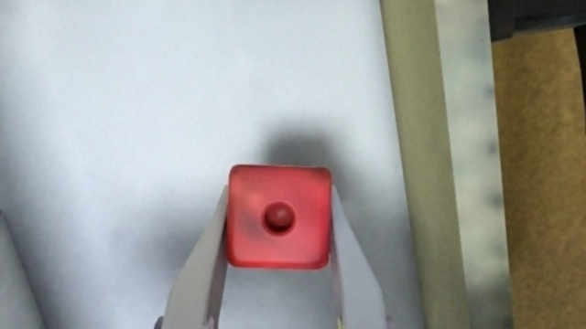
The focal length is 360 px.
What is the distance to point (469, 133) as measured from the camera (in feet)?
0.408

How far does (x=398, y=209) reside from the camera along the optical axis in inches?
7.70

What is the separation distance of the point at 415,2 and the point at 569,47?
229mm

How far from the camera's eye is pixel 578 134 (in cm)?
29.6

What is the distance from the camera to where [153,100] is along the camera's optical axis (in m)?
0.182

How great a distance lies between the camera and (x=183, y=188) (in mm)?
192

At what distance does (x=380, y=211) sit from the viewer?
0.196m

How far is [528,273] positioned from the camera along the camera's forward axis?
1.065ft

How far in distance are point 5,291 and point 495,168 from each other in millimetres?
236

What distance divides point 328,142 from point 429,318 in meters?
0.110

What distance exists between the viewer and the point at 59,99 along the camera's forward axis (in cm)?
18.1

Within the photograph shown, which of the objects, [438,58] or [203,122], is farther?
[203,122]

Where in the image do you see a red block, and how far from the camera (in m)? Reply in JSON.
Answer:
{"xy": [267, 219], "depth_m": 0.128}

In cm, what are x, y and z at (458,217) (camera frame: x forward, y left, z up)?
(13.1, -6.0, -1.9)

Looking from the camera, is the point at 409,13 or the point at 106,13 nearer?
the point at 409,13

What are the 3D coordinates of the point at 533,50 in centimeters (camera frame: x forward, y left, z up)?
(28.1, -18.7, 8.9)

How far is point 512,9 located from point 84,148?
19.7 cm

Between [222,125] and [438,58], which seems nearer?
[438,58]
